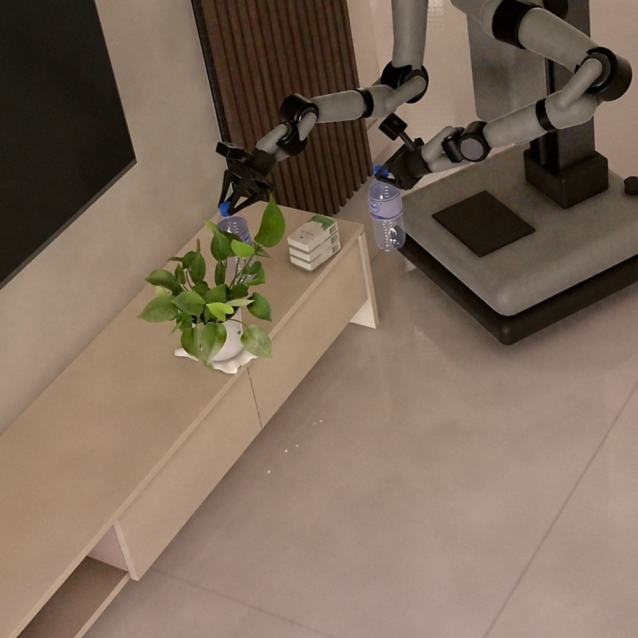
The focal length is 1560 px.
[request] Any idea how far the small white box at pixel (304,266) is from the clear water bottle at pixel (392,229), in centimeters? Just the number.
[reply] 21
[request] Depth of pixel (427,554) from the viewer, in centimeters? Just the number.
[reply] 302
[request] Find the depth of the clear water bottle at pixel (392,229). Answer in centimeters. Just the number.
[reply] 322
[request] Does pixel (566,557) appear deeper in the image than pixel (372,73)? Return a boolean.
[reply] False
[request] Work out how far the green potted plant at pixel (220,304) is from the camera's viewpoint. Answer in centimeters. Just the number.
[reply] 289
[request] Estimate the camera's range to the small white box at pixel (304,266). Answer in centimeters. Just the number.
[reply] 329
